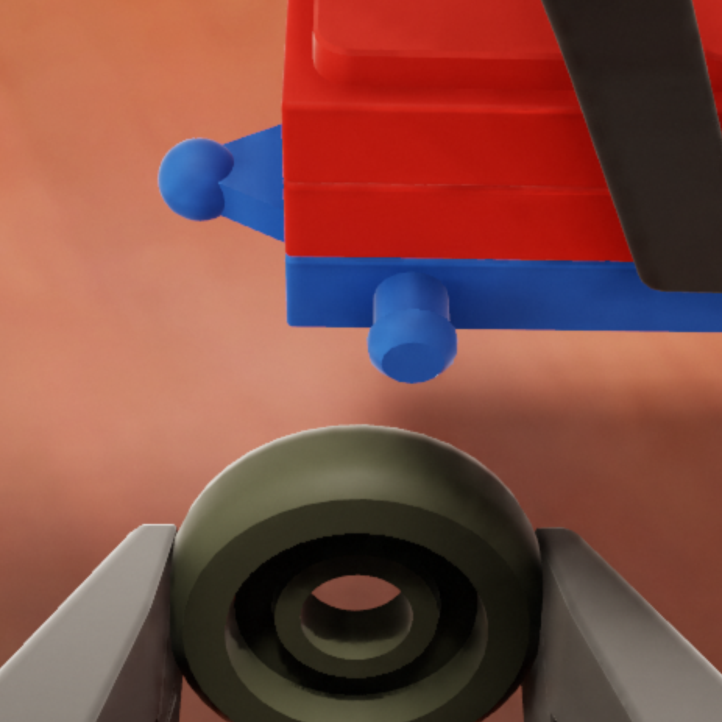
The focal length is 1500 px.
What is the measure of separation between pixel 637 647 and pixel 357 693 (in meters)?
0.032

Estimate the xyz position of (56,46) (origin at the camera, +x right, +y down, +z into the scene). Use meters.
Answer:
(-0.064, -0.066, 0.313)

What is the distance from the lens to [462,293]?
141 millimetres

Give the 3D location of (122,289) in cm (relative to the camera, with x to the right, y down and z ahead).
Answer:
(-4.3, -1.3, 27.1)

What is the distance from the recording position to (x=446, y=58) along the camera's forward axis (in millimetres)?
123

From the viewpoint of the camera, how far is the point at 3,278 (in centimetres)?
27.2

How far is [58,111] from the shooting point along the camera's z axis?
0.300m

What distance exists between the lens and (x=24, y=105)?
0.989 feet

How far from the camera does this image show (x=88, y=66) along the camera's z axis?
31.0 centimetres

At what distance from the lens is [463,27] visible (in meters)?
0.125

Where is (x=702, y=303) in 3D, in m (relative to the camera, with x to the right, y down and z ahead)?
(0.033, -0.006, 0.142)

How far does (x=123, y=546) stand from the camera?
10.7cm

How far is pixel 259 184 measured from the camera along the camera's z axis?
148mm
